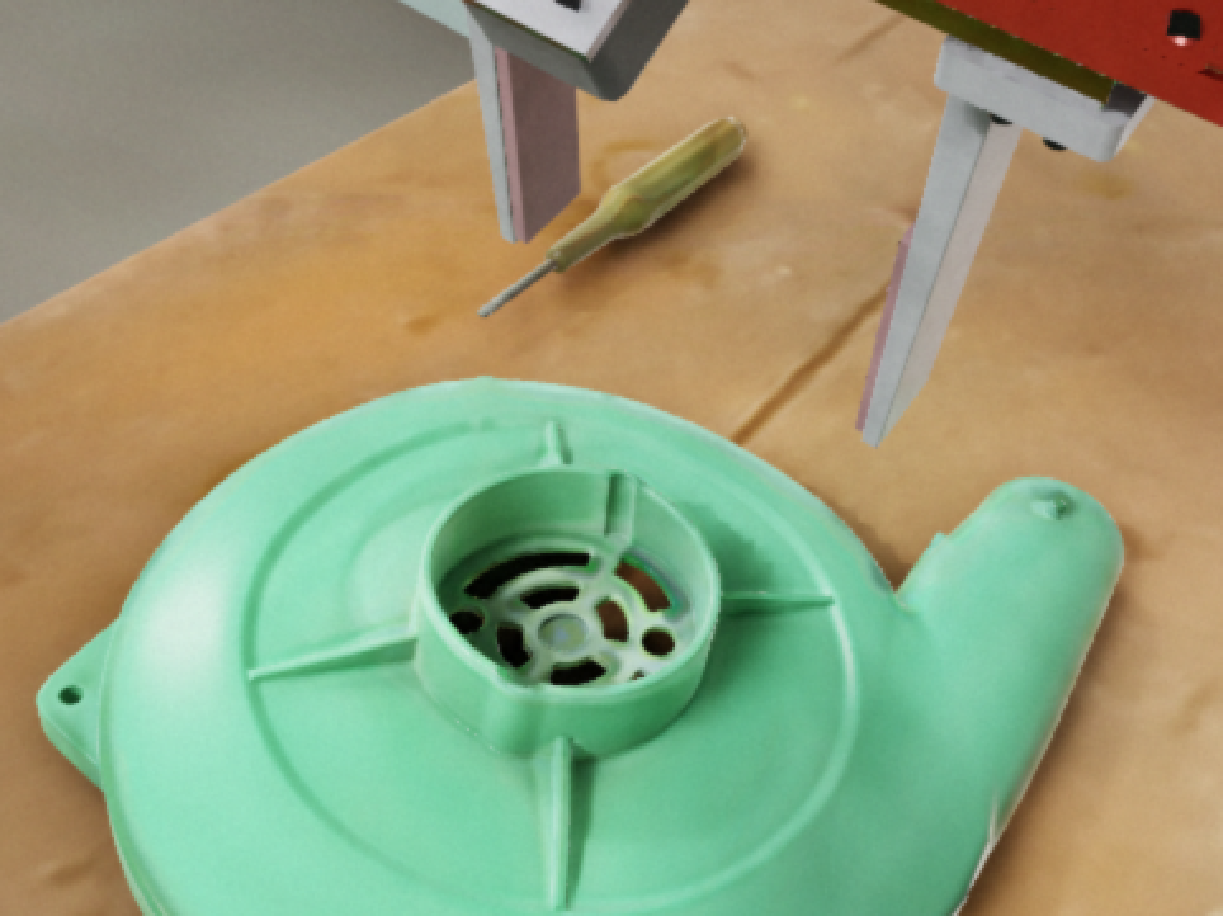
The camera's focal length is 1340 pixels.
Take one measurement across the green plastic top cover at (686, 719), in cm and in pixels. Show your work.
Actual size ≈ 20.7 cm
Edge pixels: (41, 719), (1060, 719)
Apparent size = 1060 − 41 = 1019 px
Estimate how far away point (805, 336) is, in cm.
39.8
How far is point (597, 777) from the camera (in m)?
0.256
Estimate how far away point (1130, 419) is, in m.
0.399
